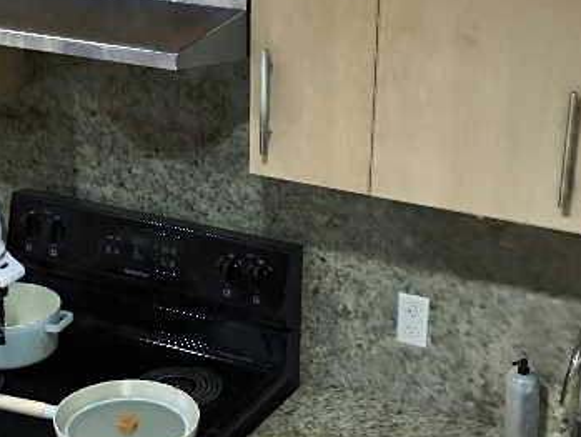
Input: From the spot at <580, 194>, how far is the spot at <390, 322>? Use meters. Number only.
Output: 0.71
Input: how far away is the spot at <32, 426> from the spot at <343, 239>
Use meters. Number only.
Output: 0.77
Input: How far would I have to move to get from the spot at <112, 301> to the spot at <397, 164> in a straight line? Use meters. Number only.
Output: 0.95
